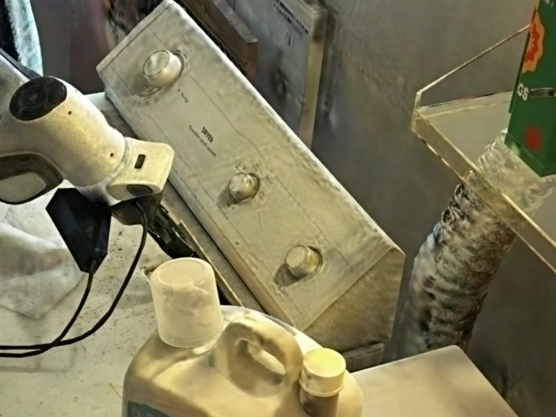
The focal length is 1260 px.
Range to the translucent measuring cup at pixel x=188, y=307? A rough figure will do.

1.2 meters

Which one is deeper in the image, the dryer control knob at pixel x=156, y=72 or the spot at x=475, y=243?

the dryer control knob at pixel x=156, y=72

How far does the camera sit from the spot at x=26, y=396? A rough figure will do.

1.5 meters

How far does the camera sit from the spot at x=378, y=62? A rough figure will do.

2.1 meters

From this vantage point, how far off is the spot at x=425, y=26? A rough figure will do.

2.0 meters

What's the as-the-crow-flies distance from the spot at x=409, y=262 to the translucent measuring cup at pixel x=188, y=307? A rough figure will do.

1.0 meters

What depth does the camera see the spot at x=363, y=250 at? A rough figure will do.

1.6 meters

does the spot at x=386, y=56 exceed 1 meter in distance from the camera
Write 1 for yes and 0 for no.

1

